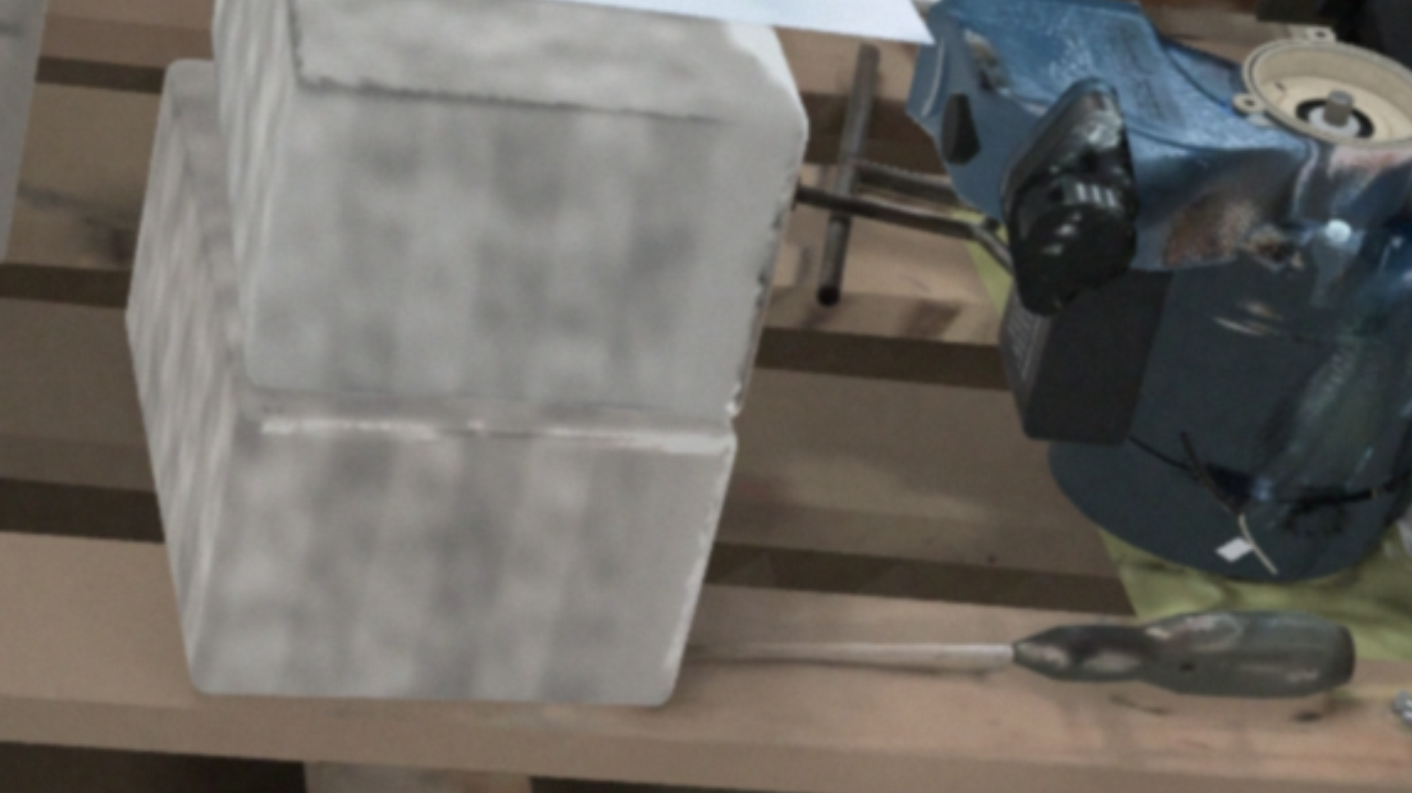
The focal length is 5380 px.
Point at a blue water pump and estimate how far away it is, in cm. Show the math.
Location: (1243, 326)
Opposite edges: (1160, 556), (1231, 59)
Apparent size = √((1231 - 1160)² + (556 - 59)²) = 502 px
Actual size ≈ 19.4 cm
Depth = focal length × actual size / apparent size = 5380 × 19.4 / 502 = 207.9 cm
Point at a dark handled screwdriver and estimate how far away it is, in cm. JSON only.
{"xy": [1302, 668], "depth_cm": 198.3}
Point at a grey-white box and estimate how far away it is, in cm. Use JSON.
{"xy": [432, 158], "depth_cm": 177.3}
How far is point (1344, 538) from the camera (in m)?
2.060
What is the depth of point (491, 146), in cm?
177.3
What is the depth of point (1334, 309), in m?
2.001
